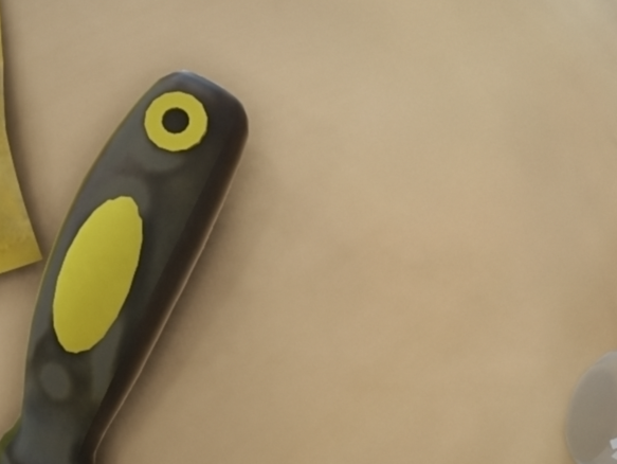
I want to know how far the point at [539, 427] is from the camera.
=> approx. 11 cm
What's the range from the camera to the point at [334, 146]?
=> approx. 11 cm
Next: the point at [220, 348] or the putty knife at [134, 234], which is closer to the camera?
=> the putty knife at [134, 234]
Find out if the point at [595, 45] is farther than 42 cm from the camera
=> no
